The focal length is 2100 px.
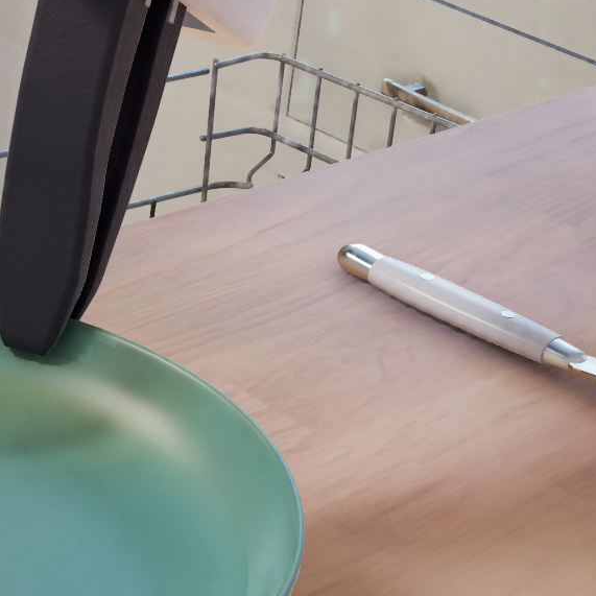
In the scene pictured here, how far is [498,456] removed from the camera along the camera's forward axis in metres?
0.627

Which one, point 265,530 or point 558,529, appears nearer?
point 265,530

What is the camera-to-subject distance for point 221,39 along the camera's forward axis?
0.605m

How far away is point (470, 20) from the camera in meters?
1.324

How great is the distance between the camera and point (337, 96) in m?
1.417

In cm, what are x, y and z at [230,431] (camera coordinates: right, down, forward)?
(-1.6, 3.2, 49.8)

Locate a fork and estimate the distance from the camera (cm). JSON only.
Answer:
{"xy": [368, 261], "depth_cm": 71.9}

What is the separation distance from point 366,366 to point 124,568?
0.682 feet

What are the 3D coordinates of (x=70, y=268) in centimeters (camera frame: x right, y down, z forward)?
(-5.6, -0.7, 51.7)

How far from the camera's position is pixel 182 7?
0.548 m

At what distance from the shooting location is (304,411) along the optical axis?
2.086 feet

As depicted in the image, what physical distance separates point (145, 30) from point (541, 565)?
181 mm

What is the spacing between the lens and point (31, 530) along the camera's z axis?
48.3 cm

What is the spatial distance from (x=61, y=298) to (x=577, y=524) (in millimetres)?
171

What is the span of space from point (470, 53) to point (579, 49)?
8.5cm

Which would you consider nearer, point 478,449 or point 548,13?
point 478,449

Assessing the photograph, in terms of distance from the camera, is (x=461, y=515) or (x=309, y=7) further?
(x=309, y=7)

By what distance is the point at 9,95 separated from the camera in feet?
5.434
